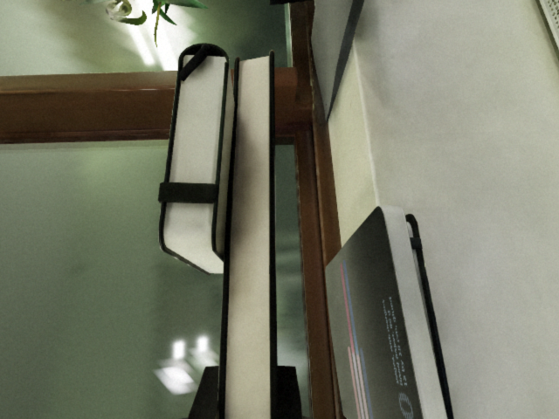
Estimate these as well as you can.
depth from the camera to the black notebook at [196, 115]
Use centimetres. 10.8 cm, roughly.
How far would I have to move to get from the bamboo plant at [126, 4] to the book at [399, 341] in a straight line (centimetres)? Somewhere around 51.8 cm.
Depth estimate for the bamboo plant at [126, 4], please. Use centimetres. Roughly 45.6 cm from the viewpoint.
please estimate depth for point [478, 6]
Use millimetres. I'd say 346 mm.
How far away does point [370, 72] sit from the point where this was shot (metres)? I'd estimate 0.319 m.
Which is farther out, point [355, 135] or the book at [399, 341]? Point [355, 135] is further away.
